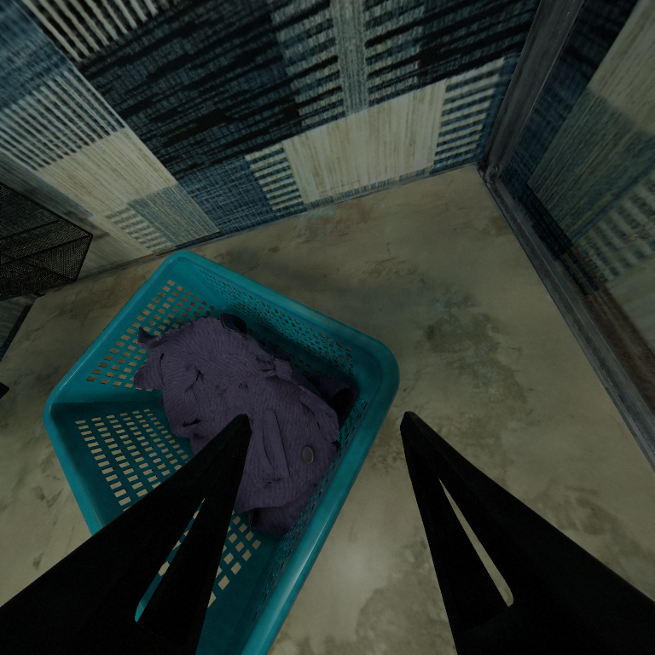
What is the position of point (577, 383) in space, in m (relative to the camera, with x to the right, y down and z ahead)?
(0.256, 0.057, 0.209)

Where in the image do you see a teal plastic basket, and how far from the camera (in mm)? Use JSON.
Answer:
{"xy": [246, 595], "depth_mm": 170}

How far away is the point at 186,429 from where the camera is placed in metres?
0.266

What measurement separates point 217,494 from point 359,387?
194 mm

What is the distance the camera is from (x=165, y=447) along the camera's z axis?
0.266 metres

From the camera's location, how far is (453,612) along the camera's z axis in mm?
63

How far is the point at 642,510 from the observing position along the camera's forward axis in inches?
6.68

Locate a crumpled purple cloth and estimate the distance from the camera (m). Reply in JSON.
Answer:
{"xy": [292, 414], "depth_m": 0.222}

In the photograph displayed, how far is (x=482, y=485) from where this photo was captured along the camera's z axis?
0.185 ft

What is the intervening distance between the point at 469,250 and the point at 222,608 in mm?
456

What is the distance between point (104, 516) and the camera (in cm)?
17.8

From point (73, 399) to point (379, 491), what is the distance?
38.8 centimetres

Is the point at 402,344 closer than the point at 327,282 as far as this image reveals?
Yes

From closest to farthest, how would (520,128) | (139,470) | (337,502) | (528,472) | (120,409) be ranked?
(337,502), (528,472), (139,470), (120,409), (520,128)

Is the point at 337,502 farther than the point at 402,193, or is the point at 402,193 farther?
the point at 402,193

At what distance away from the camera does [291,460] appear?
0.212 metres

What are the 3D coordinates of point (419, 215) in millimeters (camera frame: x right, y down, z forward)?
(151, -185, 336)

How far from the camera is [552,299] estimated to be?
243 millimetres

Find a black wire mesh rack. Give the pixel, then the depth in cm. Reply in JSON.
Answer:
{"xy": [26, 291], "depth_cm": 41.3}

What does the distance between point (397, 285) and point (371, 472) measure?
0.791 feet
